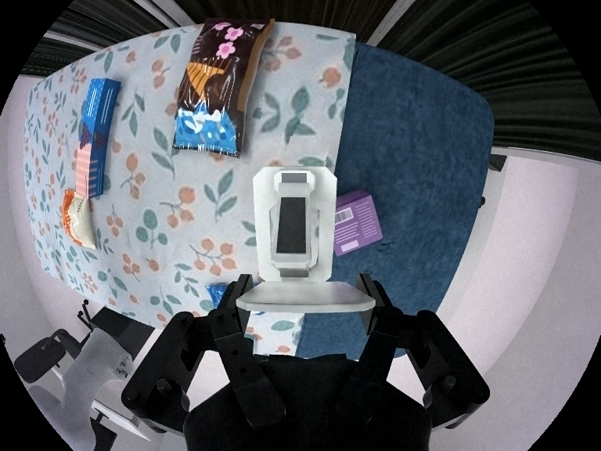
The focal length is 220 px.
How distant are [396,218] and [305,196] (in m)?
0.218

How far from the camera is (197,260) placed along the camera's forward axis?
334mm

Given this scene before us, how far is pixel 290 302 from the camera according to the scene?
9.8cm

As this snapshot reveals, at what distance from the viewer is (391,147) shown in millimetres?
281

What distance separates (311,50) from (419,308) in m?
0.483

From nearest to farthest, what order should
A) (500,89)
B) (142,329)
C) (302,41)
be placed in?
1. (302,41)
2. (500,89)
3. (142,329)

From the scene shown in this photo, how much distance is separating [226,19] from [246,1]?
16.8 cm

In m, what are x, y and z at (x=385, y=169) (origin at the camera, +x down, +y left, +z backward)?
(-0.080, -0.121, -0.291)

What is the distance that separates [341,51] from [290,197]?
246mm

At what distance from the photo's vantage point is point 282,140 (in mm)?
278

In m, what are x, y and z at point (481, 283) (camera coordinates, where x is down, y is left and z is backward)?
(0.454, -1.410, -1.265)

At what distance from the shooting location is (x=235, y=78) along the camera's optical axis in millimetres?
211

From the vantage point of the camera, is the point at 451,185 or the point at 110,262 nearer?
the point at 451,185

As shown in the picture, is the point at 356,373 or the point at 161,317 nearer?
the point at 356,373

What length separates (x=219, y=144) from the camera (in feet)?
0.858

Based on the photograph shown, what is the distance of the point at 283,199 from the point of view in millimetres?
146

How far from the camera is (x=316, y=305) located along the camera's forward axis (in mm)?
95

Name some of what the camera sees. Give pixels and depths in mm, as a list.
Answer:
- white phone stand [278,265]: 119 mm
